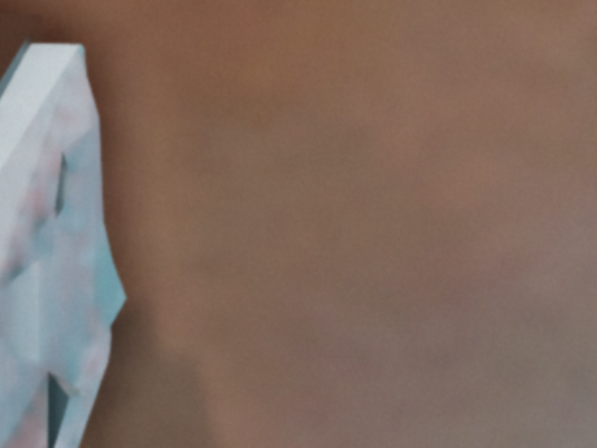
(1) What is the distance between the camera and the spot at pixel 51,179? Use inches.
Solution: 2.5 in.
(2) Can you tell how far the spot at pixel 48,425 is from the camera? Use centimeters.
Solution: 6.3 cm.
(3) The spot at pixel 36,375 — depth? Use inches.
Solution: 2.4 in.
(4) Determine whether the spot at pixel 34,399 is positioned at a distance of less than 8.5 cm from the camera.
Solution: Yes.
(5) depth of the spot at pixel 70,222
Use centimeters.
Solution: 6.4 cm.
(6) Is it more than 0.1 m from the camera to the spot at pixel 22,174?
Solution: No.
